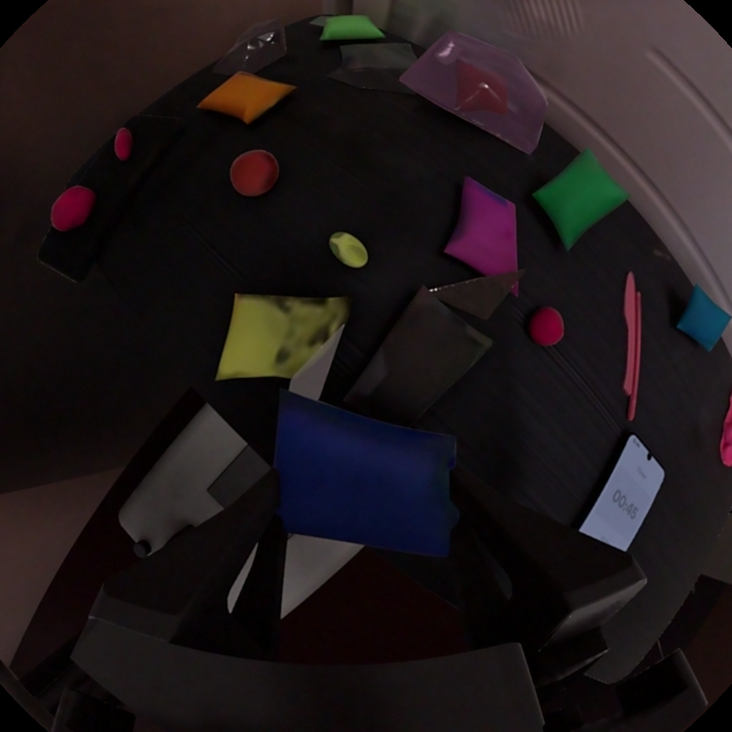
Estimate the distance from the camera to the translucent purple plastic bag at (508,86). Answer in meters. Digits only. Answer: 0.185
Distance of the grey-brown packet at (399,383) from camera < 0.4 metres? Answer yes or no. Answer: Yes
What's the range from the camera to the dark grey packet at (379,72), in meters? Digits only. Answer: 0.219
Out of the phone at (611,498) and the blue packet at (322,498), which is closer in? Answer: blue packet
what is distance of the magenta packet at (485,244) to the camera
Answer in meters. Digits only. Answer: 0.183
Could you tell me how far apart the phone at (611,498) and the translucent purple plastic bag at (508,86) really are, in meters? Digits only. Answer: 0.327
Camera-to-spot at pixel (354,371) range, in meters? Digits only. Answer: 0.191
